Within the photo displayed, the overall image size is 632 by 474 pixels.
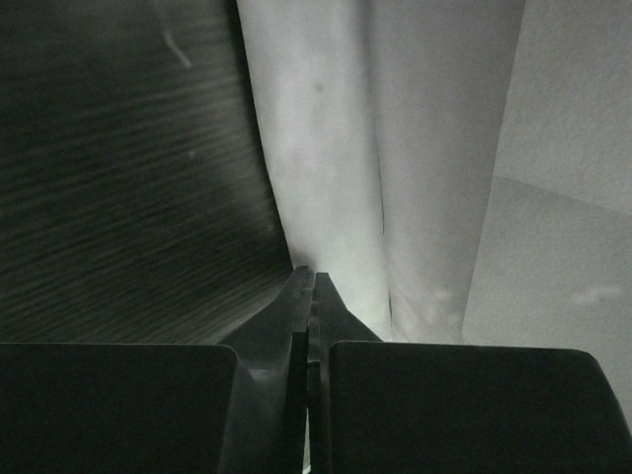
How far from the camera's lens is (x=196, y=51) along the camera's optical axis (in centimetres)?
9.1

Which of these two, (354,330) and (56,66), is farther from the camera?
(354,330)

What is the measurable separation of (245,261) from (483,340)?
71 millimetres

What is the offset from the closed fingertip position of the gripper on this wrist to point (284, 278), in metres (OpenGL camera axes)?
(-0.009, -0.005, -0.009)

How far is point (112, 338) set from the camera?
0.373ft

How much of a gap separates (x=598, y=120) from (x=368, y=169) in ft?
0.254

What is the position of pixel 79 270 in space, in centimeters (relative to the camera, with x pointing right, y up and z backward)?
(-4.9, -0.7, -9.7)

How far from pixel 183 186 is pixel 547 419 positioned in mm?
89

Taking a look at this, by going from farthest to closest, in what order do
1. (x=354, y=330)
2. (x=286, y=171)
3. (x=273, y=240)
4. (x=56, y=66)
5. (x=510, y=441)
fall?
(x=273, y=240)
(x=286, y=171)
(x=354, y=330)
(x=56, y=66)
(x=510, y=441)

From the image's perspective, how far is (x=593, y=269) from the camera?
9.3 cm

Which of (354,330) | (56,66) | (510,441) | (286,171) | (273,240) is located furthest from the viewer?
(273,240)

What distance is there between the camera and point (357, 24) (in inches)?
4.19

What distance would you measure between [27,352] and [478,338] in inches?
4.77

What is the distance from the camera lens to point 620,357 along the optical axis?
10.3 centimetres

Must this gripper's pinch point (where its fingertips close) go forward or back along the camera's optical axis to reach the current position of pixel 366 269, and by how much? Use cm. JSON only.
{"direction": "forward", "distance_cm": 3.4}

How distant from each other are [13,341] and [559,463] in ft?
0.329

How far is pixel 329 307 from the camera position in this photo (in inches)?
4.35

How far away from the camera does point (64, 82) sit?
0.254 ft

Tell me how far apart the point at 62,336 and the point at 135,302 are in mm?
17

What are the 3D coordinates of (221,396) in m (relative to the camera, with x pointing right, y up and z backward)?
(-0.007, -0.012, -0.034)

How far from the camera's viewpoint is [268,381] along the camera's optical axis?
0.058m

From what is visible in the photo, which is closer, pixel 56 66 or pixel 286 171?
pixel 56 66

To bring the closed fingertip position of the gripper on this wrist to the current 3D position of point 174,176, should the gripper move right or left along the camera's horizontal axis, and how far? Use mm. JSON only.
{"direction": "left", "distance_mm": 30}

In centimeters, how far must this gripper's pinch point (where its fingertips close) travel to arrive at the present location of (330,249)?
1.1

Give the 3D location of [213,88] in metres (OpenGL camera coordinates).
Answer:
(-0.021, 0.031, -0.098)

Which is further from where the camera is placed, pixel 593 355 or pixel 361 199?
pixel 361 199

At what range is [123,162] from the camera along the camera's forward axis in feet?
0.302
